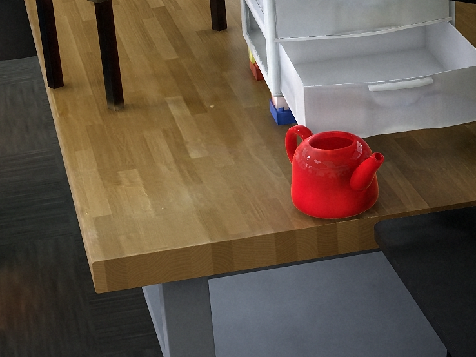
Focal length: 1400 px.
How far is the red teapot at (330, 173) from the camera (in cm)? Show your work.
Real span ≈ 10.9 cm
Edge pixels: (292, 168), (377, 181)
Apparent span = √((377 - 292)² + (181 - 168)²) = 86 px
Depth = focal length × real span / apparent span = 1400 × 10.9 / 86 = 177.4 cm
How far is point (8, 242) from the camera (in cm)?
349.0
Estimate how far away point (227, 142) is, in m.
2.041
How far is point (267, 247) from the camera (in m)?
1.761
